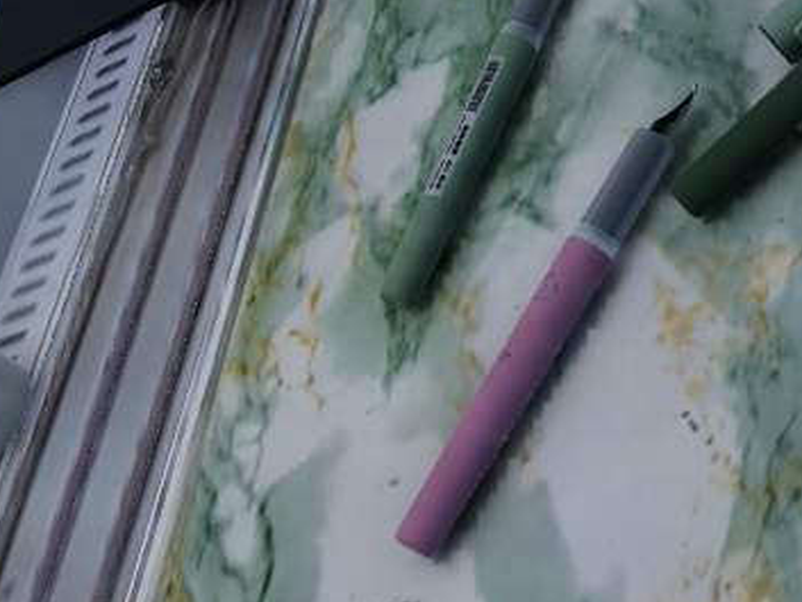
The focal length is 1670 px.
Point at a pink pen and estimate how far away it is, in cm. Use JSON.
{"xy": [521, 369], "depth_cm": 37.1}
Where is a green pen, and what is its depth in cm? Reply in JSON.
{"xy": [453, 189], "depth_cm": 42.6}
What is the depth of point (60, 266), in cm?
56.5
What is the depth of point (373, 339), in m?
0.429
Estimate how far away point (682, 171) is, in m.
0.383
